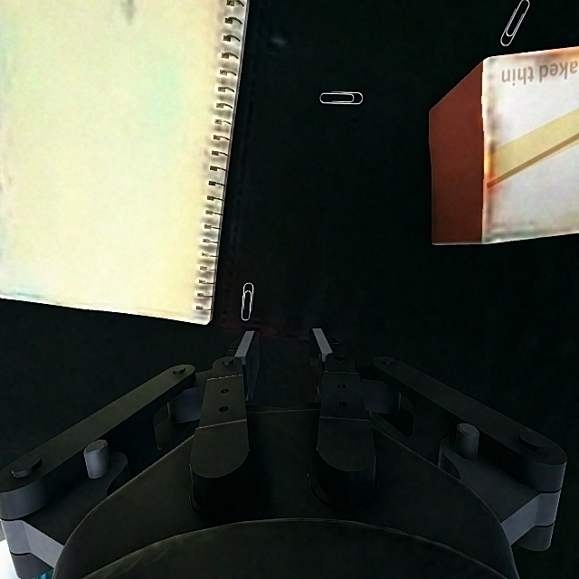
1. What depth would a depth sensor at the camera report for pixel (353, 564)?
0.021 m
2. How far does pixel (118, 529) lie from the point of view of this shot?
0.049 m
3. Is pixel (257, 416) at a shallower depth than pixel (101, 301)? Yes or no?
yes
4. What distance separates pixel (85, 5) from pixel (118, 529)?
0.249 m
